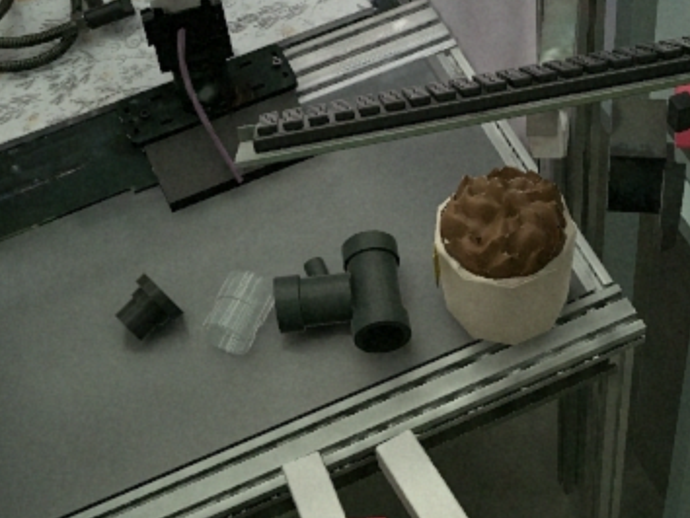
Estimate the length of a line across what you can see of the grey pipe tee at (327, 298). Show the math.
Actual span ≈ 12.5 cm
Opposite edges: (274, 308), (399, 287)
Apparent span = √((399 − 274)² + (308 − 287)²) = 127 px
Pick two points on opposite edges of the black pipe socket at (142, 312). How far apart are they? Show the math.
Actual span ≈ 5.3 cm
Opposite edges: (127, 328), (164, 292)
Apparent span = √((164 − 127)² + (328 − 292)²) = 52 px
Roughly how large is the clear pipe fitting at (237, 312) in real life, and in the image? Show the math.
Actual span ≈ 8.4 cm
Opposite edges: (220, 348), (257, 274)
Apparent span = √((257 − 220)² + (348 − 274)²) = 83 px
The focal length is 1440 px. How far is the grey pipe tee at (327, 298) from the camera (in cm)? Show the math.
Distance = focal length × actual span / apparent span = 1440 × 12.5 / 127 = 141.7 cm
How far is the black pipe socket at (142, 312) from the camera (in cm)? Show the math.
Distance = focal length × actual span / apparent span = 1440 × 5.3 / 52 = 146.8 cm
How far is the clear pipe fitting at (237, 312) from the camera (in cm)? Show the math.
Distance = focal length × actual span / apparent span = 1440 × 8.4 / 83 = 145.7 cm
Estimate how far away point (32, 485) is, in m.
1.389
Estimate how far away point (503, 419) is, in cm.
148.2
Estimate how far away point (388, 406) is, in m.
1.414
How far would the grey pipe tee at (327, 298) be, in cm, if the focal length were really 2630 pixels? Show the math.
Distance = focal length × actual span / apparent span = 2630 × 12.5 / 127 = 258.9 cm
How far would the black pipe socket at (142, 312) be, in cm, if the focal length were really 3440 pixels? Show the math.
Distance = focal length × actual span / apparent span = 3440 × 5.3 / 52 = 350.6 cm
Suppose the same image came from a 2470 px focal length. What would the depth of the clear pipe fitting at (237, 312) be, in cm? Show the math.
Distance = focal length × actual span / apparent span = 2470 × 8.4 / 83 = 250.0 cm
